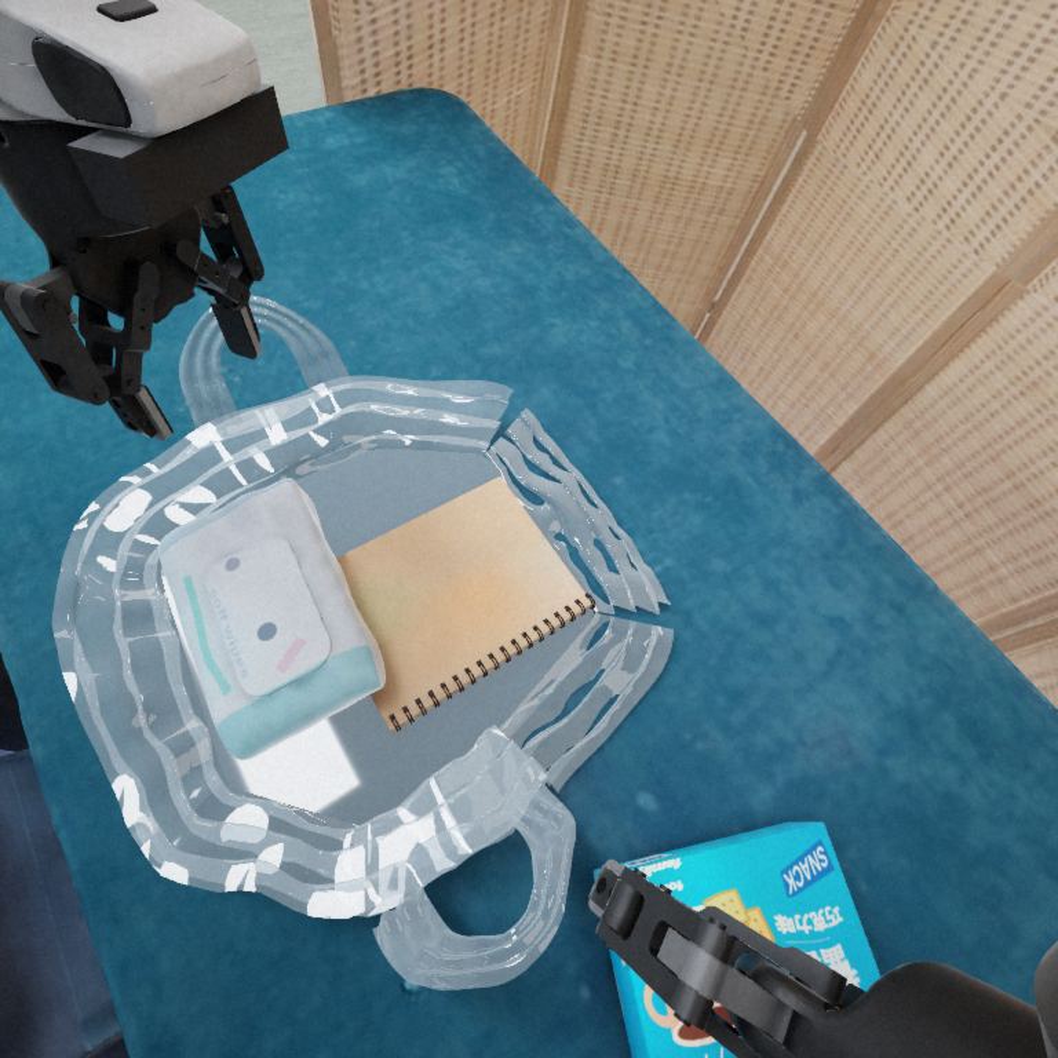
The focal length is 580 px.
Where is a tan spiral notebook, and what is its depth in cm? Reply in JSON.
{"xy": [466, 609], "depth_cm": 47.4}
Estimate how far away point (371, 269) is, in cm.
65.3
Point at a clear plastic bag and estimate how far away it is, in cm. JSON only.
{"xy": [329, 788], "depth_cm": 41.3}
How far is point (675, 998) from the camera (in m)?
0.161
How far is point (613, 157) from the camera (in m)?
1.085
